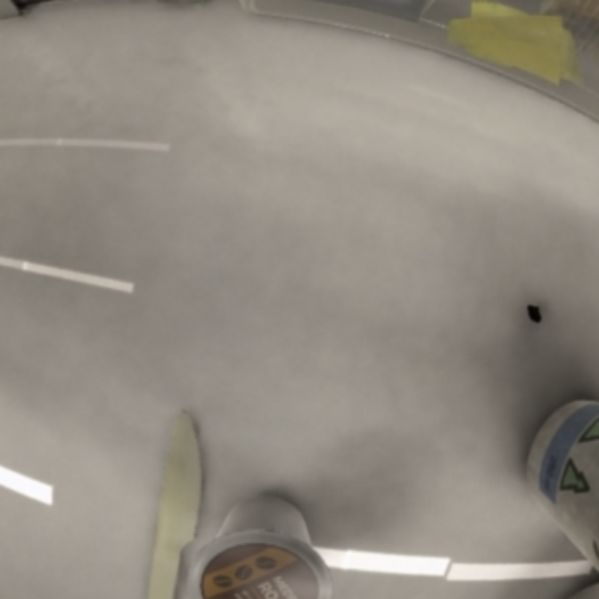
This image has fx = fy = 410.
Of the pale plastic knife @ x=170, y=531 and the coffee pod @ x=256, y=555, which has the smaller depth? The coffee pod.
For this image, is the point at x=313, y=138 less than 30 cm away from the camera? Yes.
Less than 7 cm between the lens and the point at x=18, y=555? No.
